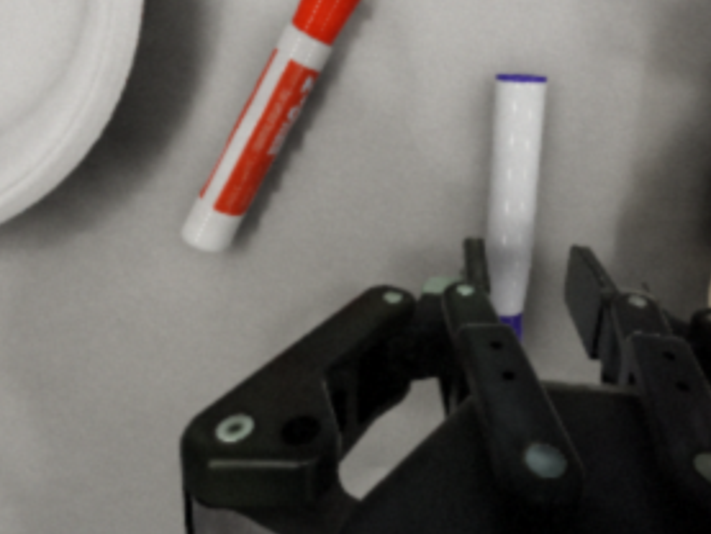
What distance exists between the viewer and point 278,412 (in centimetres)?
9.0

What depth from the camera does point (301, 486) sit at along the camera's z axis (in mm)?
83

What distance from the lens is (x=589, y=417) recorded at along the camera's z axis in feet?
0.281

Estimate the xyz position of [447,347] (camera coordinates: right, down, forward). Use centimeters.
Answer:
(2.7, 1.8, 12.5)

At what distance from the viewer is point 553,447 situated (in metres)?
0.072

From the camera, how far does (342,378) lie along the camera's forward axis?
4.16 inches

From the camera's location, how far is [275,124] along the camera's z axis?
179 mm

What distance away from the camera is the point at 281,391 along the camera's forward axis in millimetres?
95

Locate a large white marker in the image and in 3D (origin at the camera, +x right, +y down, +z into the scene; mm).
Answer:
[517, 196], at (64, -28, 167)

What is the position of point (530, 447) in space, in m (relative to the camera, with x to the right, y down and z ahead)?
(0.028, 0.025, 0.073)

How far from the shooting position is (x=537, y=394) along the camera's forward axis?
0.270ft
